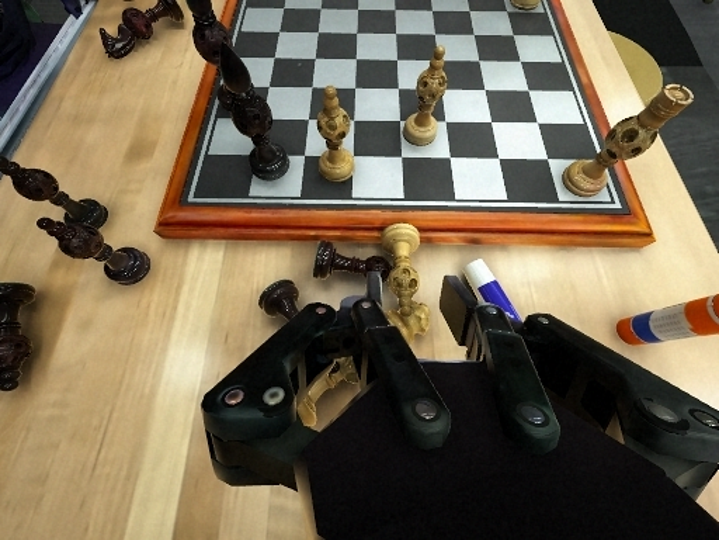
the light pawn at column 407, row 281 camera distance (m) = 0.183
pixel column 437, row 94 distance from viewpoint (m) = 0.203
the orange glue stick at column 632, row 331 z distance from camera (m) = 0.195
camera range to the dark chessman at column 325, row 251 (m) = 0.198
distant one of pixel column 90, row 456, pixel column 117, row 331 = pixel column 117, row 331
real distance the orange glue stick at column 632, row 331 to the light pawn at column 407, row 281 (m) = 0.155
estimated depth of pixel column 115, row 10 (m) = 0.340
